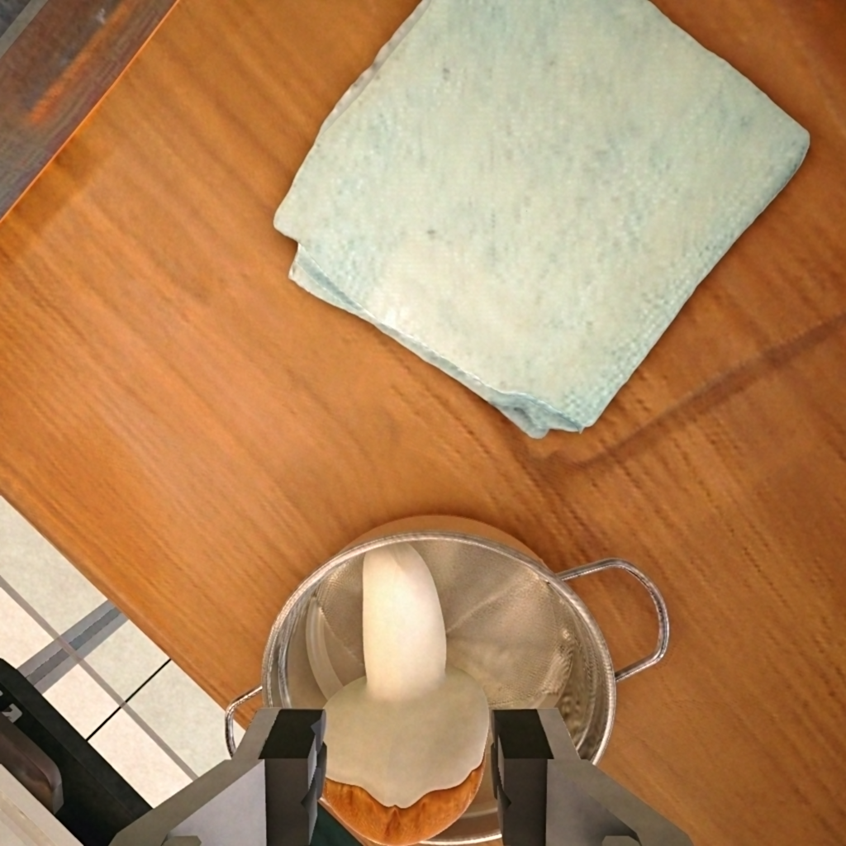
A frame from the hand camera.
Tell me the sideways distance I'd have to cover to line up with pixel 838,658. A rough figure will do.
0.14 m right.
Tell me the sideways distance I'd have to cover to line up with pixel 451,724. A rough figure will do.
0.01 m right.
Tell me the sideways distance I'd have to cover to line up with pixel 736,718. A rough figure will do.
0.11 m right.
In the direction the gripper is pointing, how far off is the light blue folded cloth at 464,156? A rough figure will do.
0.03 m.
